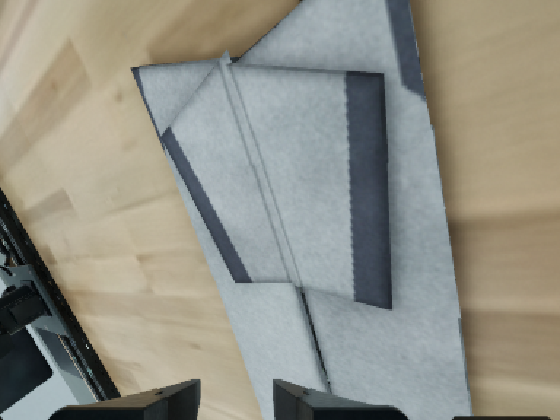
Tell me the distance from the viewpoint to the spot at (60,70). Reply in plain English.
About 27.9 cm from the camera.
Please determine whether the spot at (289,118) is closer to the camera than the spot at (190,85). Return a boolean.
true
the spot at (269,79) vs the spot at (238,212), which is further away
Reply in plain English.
The spot at (238,212), by depth.
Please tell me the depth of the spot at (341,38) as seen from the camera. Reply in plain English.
Roughly 13.9 cm from the viewpoint.
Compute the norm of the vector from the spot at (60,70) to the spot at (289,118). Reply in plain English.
Roughly 22.6 cm.
